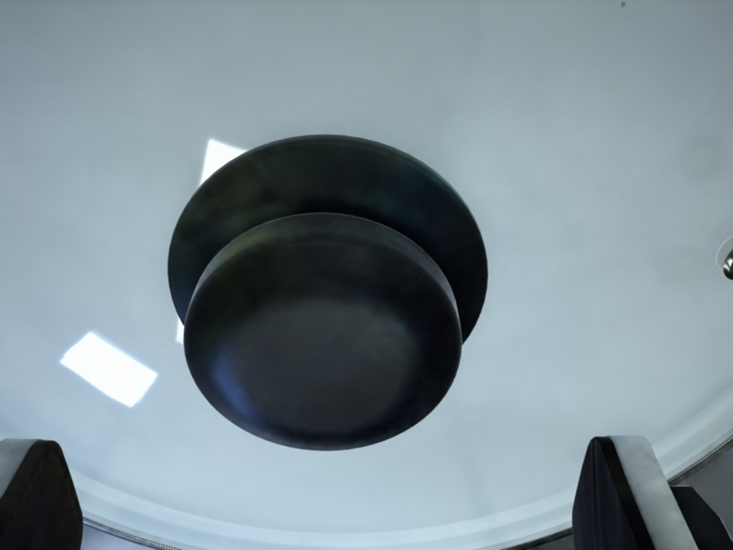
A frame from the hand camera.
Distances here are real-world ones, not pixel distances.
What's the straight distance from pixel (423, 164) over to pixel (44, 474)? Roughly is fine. 0.07 m
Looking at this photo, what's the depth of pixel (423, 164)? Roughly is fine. 0.12 m
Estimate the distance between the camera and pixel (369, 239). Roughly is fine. 0.11 m
